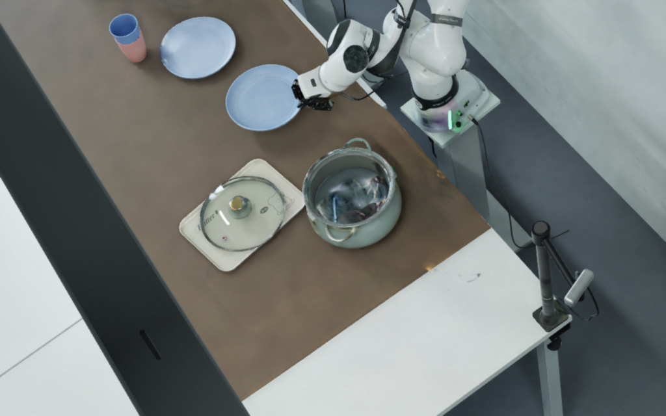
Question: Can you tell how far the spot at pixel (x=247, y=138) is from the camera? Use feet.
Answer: Somewhere near 13.0 feet.

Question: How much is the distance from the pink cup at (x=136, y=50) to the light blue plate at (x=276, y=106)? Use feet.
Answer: Around 1.6 feet, point to point.

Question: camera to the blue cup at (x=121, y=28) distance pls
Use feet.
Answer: It's 13.5 feet away.

